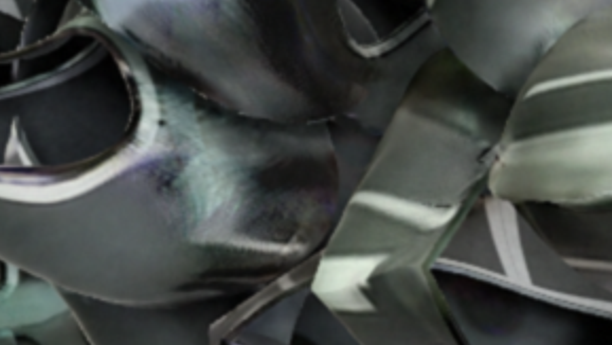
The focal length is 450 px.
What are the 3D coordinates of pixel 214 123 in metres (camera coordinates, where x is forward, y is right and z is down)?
(0.171, -0.029, -0.016)

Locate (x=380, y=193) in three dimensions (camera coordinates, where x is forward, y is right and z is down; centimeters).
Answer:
(13.2, 2.4, 0.7)

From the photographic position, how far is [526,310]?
0.188 meters

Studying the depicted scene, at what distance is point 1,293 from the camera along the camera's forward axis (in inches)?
8.51

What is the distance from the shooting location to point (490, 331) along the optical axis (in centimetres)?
18.8

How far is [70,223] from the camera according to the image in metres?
0.145

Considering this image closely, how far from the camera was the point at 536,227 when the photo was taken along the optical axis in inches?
4.21

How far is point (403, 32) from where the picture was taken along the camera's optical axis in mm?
208

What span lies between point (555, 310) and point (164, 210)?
0.171m

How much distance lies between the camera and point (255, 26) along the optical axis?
0.575ft

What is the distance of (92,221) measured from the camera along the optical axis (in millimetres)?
144

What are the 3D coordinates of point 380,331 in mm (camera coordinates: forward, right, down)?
(103, 19, 39)

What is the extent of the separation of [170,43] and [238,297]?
4.01 inches

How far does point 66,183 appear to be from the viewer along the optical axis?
0.144 meters
